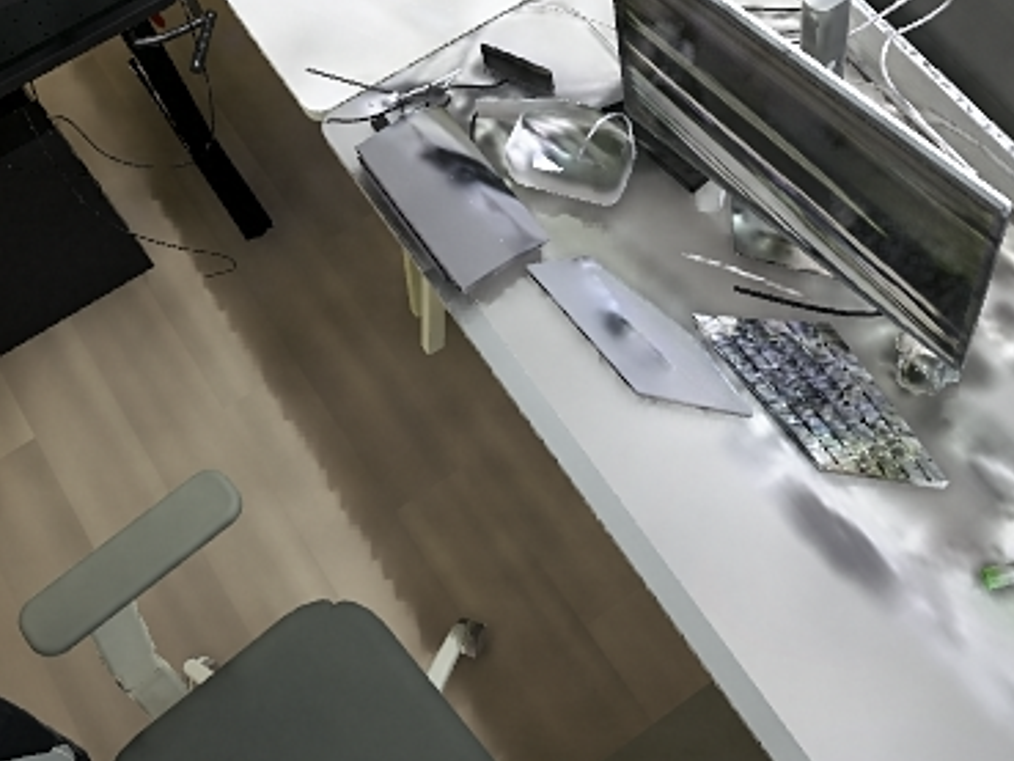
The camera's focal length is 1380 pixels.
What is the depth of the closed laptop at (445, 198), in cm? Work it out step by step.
True span ~ 15.0 cm
Endpoints: (410, 225), (490, 165)
Span in pixels = sqrt((490 - 410)**2 + (225 - 165)**2) = 100 px
Depth = focal length * true span / span in pixels = 1380 * 15.0 / 100 = 207.0 cm
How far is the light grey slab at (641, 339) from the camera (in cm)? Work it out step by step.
True span ~ 10.9 cm
Endpoints: (610, 367), (667, 316)
Span in pixels = sqrt((667 - 610)**2 + (367 - 316)**2) = 76 px
Depth = focal length * true span / span in pixels = 1380 * 10.9 / 76 = 197.9 cm
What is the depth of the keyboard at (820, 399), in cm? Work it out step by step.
True span ~ 13.7 cm
Endpoints: (783, 431), (861, 365)
Span in pixels = sqrt((861 - 783)**2 + (431 - 365)**2) = 102 px
Depth = focal length * true span / span in pixels = 1380 * 13.7 / 102 = 185.4 cm
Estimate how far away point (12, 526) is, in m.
2.630
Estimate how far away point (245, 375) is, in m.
2.749
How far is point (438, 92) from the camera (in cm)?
211.5
